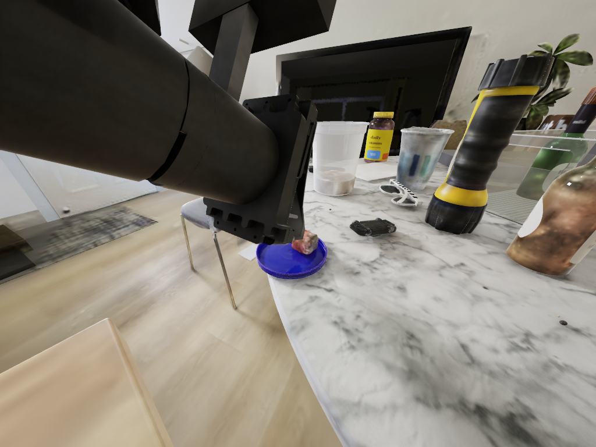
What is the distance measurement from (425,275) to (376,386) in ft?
0.43

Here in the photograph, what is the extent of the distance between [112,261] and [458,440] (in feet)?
6.10

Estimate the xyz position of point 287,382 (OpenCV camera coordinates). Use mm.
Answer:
(-38, 602, 717)

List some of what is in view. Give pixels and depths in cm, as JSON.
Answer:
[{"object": "red capped bottle", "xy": [555, 233], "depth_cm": 18.9}, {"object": "yellow capped jar", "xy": [375, 146], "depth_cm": 64.0}, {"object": "chair", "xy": [196, 216], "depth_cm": 94.1}, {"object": "cup", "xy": [426, 155], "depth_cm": 38.8}, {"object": "translucent plastic tub", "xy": [340, 149], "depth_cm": 35.3}]

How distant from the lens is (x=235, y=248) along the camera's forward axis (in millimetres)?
1454

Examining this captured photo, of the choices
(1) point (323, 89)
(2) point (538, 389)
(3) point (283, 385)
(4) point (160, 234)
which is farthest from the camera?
(4) point (160, 234)

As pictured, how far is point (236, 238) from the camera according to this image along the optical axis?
157.3cm

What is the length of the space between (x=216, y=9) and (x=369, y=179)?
448mm

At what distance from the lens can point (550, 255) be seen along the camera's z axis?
7.69 inches

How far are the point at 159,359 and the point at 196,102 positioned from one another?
1.08 metres

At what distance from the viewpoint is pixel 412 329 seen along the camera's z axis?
15.4cm

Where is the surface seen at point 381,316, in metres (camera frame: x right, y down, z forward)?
(0.072, 0.080, 0.164)

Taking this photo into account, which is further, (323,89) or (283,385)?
(323,89)

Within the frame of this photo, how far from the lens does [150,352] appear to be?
813 mm

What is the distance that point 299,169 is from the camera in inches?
5.15

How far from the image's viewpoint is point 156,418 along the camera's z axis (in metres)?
0.07

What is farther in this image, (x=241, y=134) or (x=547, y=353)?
(x=547, y=353)

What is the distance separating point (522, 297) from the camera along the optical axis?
18.0cm
